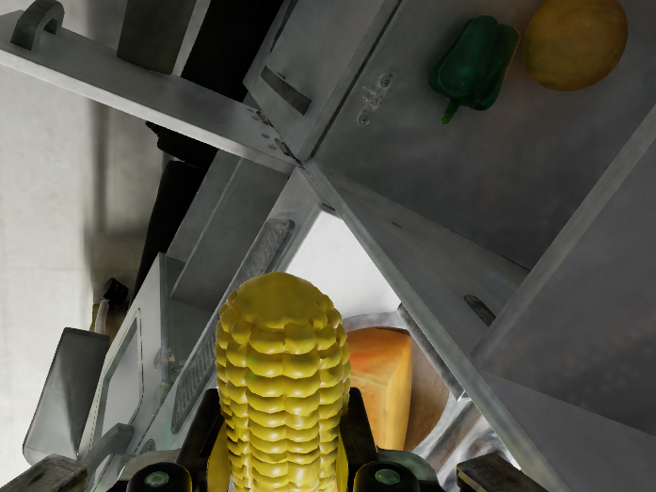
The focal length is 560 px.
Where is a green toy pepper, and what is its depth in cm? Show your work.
Location: (480, 86)
Endpoints: (441, 56), (501, 87)
Span in the image = √((501 - 441)² + (87 - 56)²) = 68 px
Physical span ≈ 4.7 cm
Distance from the camera = focal length · physical span / span in the image = 560 · 4.7 / 68 = 38.7 cm
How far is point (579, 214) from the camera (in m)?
0.19
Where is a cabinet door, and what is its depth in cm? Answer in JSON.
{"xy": [185, 104], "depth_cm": 44.3}
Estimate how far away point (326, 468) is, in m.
0.14
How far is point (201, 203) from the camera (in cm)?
71.9
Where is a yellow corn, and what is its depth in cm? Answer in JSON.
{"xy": [265, 323], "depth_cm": 11.6}
